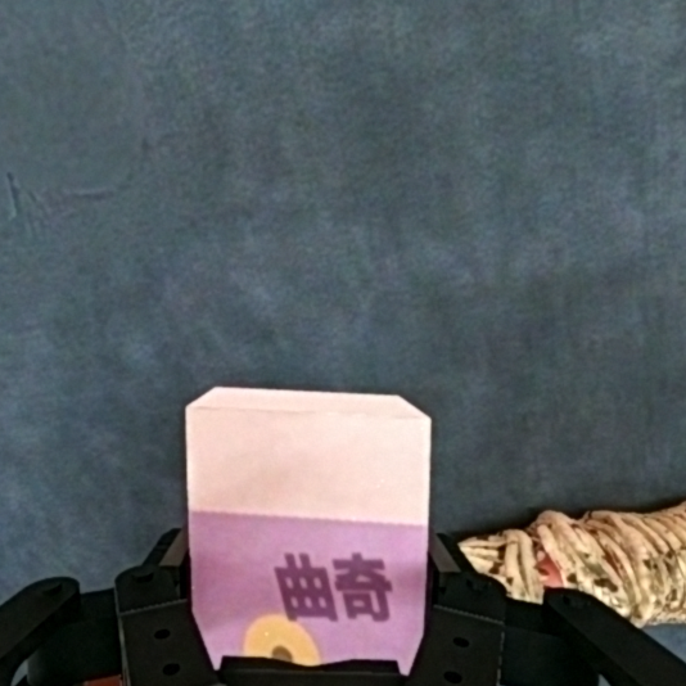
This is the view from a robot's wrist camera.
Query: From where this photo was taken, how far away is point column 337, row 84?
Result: 21 cm from the camera.
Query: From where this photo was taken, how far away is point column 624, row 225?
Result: 23 cm from the camera.
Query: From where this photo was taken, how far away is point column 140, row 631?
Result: 7 cm from the camera.
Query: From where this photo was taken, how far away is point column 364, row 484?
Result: 11 cm from the camera.
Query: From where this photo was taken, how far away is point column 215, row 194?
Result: 21 cm from the camera.
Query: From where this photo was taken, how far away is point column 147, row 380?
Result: 21 cm from the camera.
